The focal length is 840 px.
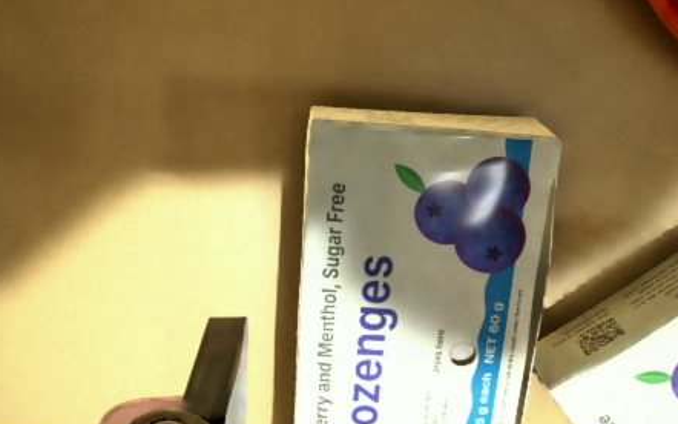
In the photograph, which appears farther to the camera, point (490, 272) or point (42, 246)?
point (42, 246)

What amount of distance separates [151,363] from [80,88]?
0.088 m

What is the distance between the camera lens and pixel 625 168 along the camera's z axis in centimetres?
24.8

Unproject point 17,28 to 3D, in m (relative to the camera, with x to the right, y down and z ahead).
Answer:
(-0.089, -0.050, 0.233)

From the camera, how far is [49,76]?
23.7 centimetres

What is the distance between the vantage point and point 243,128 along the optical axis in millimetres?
242

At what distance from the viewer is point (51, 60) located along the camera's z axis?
0.773 feet

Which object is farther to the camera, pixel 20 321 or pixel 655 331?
pixel 20 321

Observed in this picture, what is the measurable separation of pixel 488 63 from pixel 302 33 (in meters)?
0.053

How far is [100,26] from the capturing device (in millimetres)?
233

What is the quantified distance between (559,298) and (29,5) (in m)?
0.176

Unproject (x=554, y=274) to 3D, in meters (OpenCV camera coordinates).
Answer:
(0.066, 0.019, 0.258)

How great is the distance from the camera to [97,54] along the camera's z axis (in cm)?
23.5

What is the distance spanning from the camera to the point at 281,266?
0.255m

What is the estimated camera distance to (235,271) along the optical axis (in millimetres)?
256

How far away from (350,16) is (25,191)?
0.352 ft

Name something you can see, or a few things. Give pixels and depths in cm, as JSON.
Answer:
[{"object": "white box", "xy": [450, 221], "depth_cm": 22.0}]

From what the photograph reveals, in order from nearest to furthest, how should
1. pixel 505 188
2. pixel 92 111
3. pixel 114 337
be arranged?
pixel 505 188
pixel 92 111
pixel 114 337
